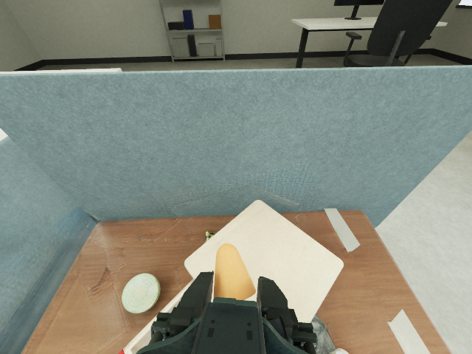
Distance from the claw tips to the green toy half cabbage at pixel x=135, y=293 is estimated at 8.0 inches.
